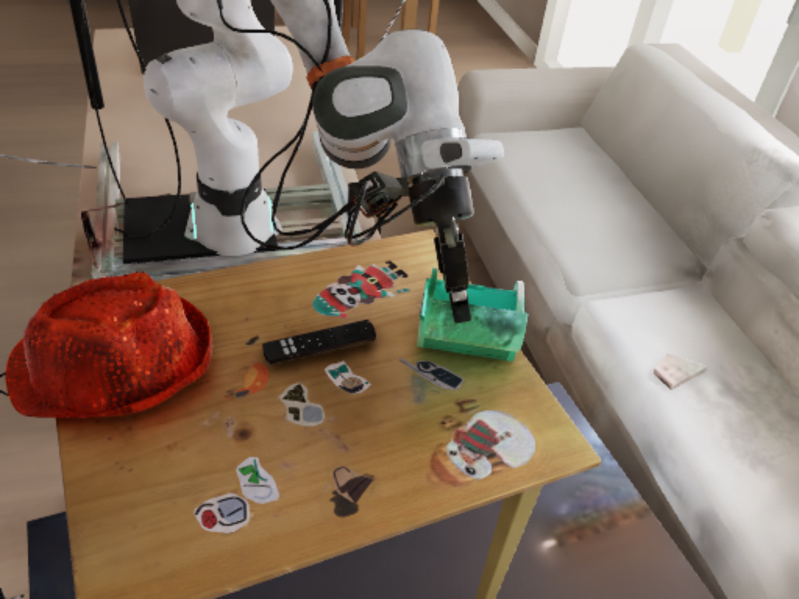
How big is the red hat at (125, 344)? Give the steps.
Physical span ≈ 25.4 cm
Edges: (8, 363), (210, 331)
Span in pixels = √((210 - 8)² + (363 - 331)²) = 205 px
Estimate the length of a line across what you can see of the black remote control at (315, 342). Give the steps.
Physical span ≈ 15.4 cm
Edges: (263, 354), (374, 329)
Span in pixels = √((374 - 263)² + (354 - 329)²) = 114 px
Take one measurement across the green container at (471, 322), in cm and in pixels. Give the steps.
Physical span ≈ 9.9 cm
Edges: (467, 353), (478, 285)
Span in pixels = √((478 - 467)² + (353 - 285)²) = 69 px
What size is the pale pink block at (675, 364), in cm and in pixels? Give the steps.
Physical span ≈ 8.2 cm
Edges: (666, 355), (691, 380)
Span in pixels = √((691 - 666)² + (380 - 355)²) = 35 px
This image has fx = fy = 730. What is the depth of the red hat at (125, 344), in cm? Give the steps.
Depth = focal length × physical span / span in pixels = 730 × 25.4 / 205 = 90.4 cm
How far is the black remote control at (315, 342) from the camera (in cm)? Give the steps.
Depth = focal length × physical span / span in pixels = 730 × 15.4 / 114 = 98.6 cm
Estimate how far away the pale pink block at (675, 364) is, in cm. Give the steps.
Depth = focal length × physical span / span in pixels = 730 × 8.2 / 35 = 171.0 cm
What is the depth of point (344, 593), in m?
1.29
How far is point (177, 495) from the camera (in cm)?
82.0
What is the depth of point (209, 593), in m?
0.74
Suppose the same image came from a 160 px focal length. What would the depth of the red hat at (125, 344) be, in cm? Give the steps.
Depth = focal length × physical span / span in pixels = 160 × 25.4 / 205 = 19.8 cm
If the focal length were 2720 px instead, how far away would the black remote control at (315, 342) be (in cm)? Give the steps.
Depth = focal length × physical span / span in pixels = 2720 × 15.4 / 114 = 367.4 cm
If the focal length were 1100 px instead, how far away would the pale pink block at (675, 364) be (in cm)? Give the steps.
Depth = focal length × physical span / span in pixels = 1100 × 8.2 / 35 = 257.7 cm
